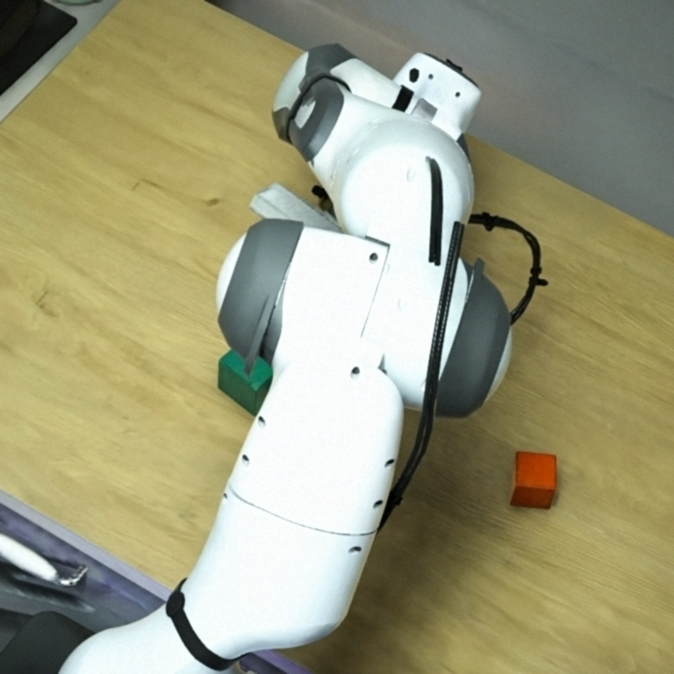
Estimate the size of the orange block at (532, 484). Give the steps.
True size: about 5.4 cm
Endpoints: (530, 507), (535, 452)
Apparent size = sqrt((535 - 530)^2 + (507 - 452)^2) = 55 px
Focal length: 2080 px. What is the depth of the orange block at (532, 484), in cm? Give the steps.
Depth = focal length * true size / apparent size = 2080 * 5.4 / 55 = 204.2 cm
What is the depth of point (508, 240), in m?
2.184
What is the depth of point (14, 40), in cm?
251.0
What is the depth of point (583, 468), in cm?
202.4
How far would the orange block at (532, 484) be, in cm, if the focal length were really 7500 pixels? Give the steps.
Depth = focal length * true size / apparent size = 7500 * 5.4 / 55 = 736.4 cm
